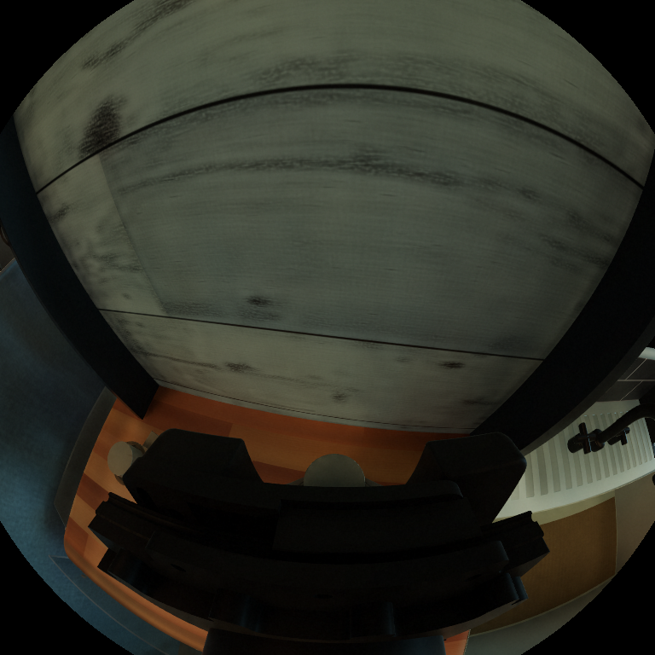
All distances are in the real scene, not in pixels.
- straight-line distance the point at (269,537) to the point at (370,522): 21 mm
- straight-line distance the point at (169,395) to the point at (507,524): 295 mm
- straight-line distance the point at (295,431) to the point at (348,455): 51 mm
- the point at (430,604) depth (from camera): 22 mm
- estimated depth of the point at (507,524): 28 mm
